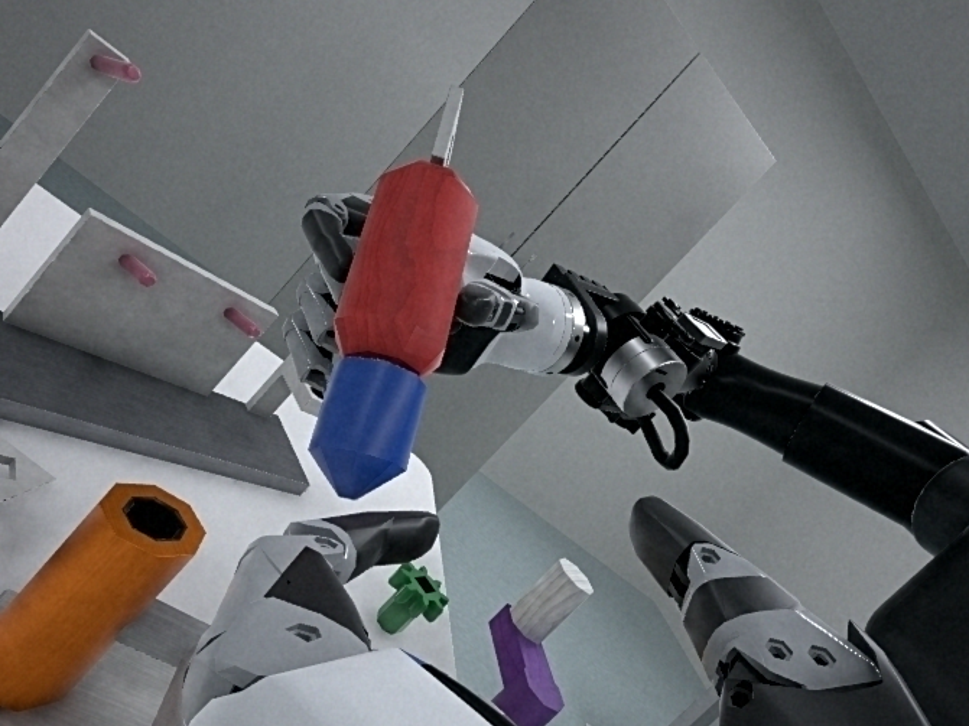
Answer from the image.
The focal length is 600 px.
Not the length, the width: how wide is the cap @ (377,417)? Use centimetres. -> Looks like 3.0 cm.
